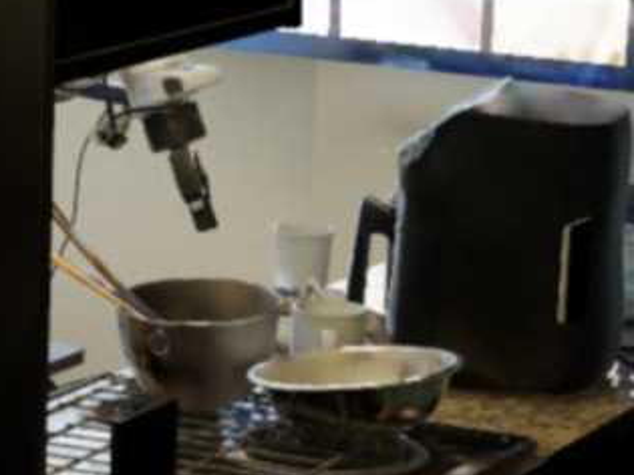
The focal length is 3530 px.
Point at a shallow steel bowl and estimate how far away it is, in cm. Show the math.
Pixel: (302, 393)
Edges: (266, 393), (444, 393)
Size in pixels = 444 - 266 = 178 px
Actual size ≈ 19.9 cm
Depth = focal length · actual size / size in pixels = 3530 · 19.9 / 178 = 394.6 cm
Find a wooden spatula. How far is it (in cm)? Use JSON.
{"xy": [67, 226], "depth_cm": 414.5}
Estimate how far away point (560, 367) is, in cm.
433.8
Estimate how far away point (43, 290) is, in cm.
292.0
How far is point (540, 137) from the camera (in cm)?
428.8
